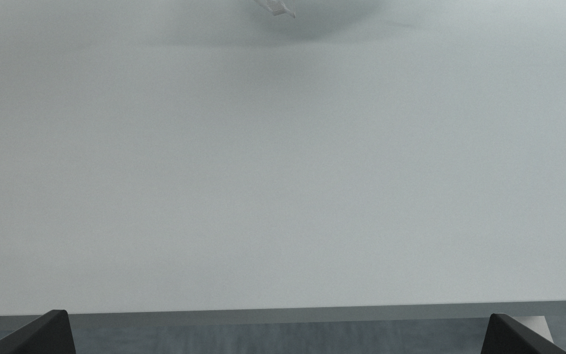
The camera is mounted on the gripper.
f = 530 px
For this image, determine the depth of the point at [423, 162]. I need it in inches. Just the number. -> 12.7
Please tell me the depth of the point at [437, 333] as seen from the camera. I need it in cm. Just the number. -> 107.4
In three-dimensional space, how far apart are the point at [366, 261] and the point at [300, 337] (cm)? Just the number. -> 84.2
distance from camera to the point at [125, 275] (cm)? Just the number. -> 27.5
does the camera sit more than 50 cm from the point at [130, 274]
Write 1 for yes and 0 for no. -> 0
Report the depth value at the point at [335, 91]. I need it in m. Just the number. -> 0.366
